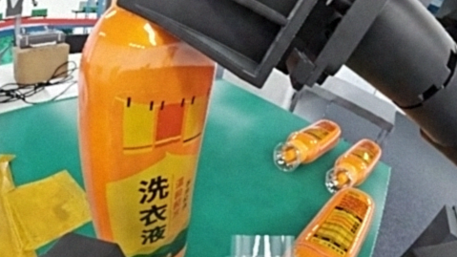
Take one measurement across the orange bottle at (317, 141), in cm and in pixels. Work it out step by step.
Physical size ~ 8.5 cm
Endpoints: (307, 127), (325, 152)
Size in the image = sqrt((325 - 307)**2 + (152 - 127)**2) = 31 px
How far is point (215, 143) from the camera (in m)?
0.542
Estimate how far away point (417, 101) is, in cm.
10.4
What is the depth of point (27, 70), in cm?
49.2
